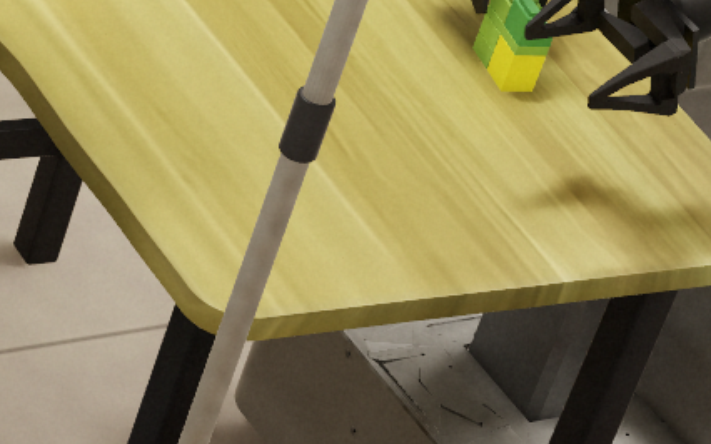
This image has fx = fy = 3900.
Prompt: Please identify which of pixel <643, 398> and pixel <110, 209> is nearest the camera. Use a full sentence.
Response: Of pixel <643, 398> and pixel <110, 209>, the shallower in depth is pixel <110, 209>.

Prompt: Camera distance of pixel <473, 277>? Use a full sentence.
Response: The estimated depth of pixel <473, 277> from the camera is 3.14 meters.

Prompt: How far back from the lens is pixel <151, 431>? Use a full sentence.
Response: Pixel <151, 431> sits 3.16 meters from the camera.

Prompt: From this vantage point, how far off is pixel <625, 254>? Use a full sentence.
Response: The distance from the camera to pixel <625, 254> is 3.23 meters.

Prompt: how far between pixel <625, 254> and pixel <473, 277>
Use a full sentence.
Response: From pixel <625, 254> to pixel <473, 277> it is 0.16 meters.

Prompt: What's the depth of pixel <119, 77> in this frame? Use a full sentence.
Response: The distance from the camera to pixel <119, 77> is 3.22 meters.

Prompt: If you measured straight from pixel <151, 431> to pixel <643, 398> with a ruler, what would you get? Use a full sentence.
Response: The Euclidean distance from pixel <151, 431> to pixel <643, 398> measures 0.92 meters.

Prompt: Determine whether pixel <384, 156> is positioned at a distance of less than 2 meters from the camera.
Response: no

